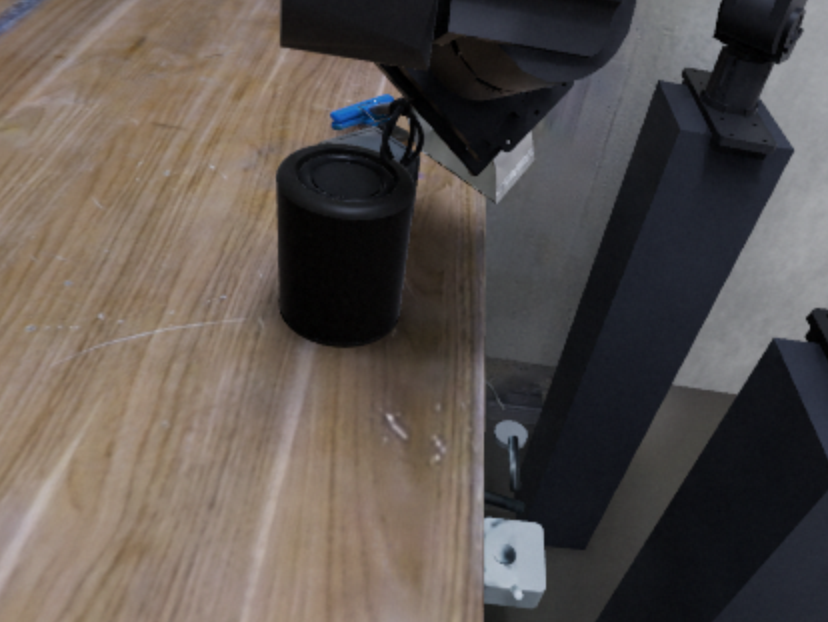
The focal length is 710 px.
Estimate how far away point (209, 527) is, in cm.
35.2
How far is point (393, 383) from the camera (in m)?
0.444
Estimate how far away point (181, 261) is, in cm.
48.9
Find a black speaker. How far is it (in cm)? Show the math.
Location: (371, 211)
Edges: (276, 209), (409, 228)
Size in the image = sqrt((409 - 276)**2 + (228 - 209)**2) = 134 px
Real size ~ 7.7 cm
Distance from the camera = focal length * real size / size in the image = 710 * 7.7 / 134 = 40.8 cm
